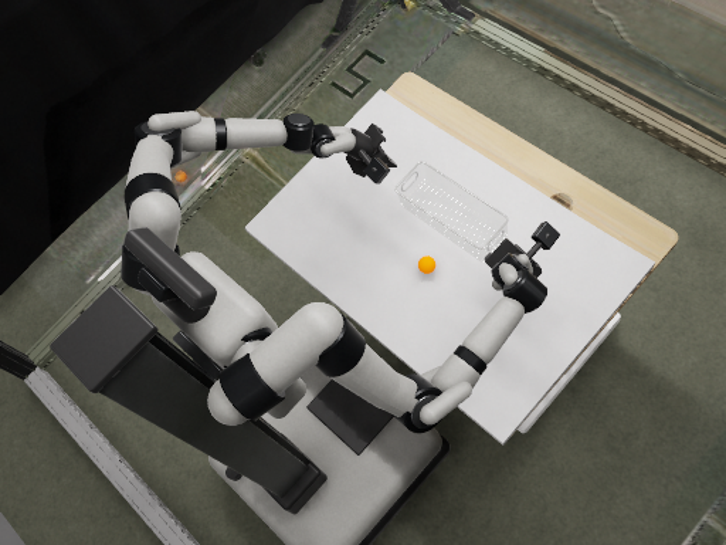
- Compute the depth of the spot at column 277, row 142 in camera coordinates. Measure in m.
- 1.59 m
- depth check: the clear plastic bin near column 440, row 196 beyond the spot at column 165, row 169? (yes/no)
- yes
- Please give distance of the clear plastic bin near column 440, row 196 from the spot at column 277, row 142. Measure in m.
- 0.43 m
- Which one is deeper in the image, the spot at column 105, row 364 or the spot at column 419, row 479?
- the spot at column 419, row 479
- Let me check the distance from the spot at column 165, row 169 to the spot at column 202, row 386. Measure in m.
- 0.39 m
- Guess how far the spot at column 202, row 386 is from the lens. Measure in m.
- 1.33 m
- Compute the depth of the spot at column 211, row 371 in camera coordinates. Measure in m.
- 1.34 m
